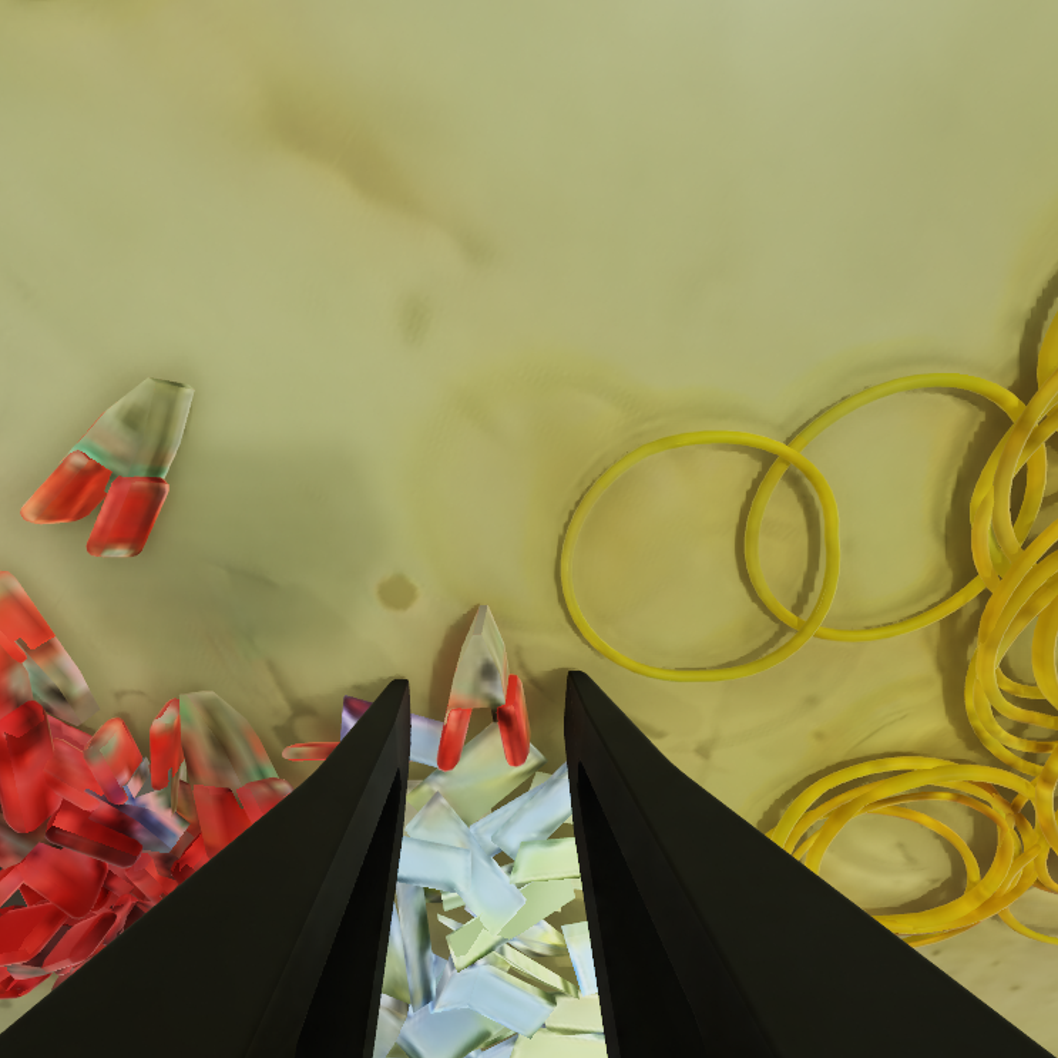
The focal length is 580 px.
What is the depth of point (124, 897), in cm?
12.1
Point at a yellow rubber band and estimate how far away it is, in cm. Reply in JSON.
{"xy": [791, 647], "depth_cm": 9.9}
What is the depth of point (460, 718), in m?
0.099
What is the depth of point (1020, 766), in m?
0.108
